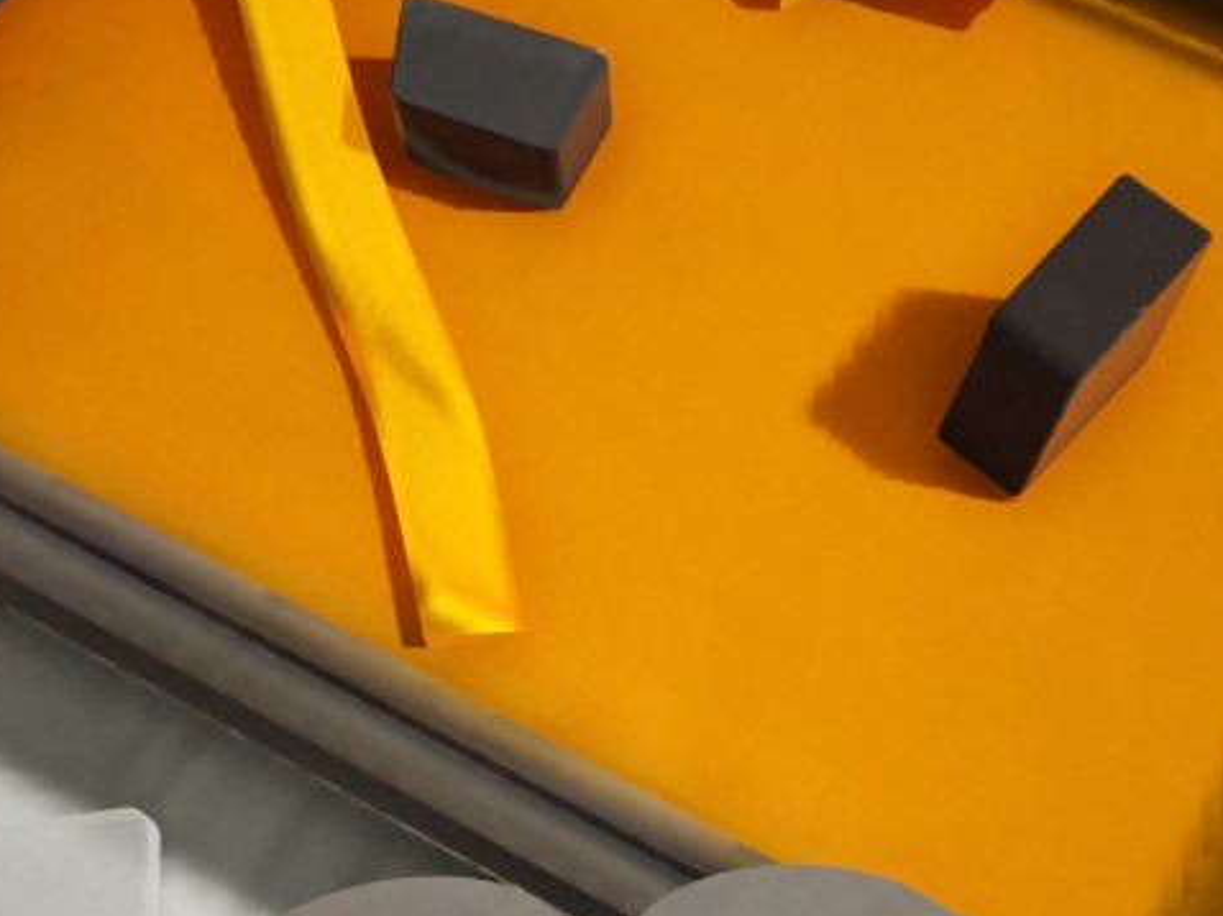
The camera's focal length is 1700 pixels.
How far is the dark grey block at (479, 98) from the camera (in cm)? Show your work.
Actual span ≈ 2.2 cm
Edges: (391, 69), (603, 139)
Span in the image = √((603 − 391)² + (139 − 69)²) = 223 px
Depth = focal length × actual span / span in the image = 1700 × 2.2 / 223 = 16.8 cm
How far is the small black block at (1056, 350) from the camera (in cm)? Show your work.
Actual span ≈ 3.0 cm
Edges: (959, 456), (1184, 213)
Span in the image = √((1184 − 959)² + (456 − 213)²) = 331 px
Depth = focal length × actual span / span in the image = 1700 × 3.0 / 331 = 15.4 cm
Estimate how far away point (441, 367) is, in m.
0.17
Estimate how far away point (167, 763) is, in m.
0.16
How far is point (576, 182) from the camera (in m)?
0.17
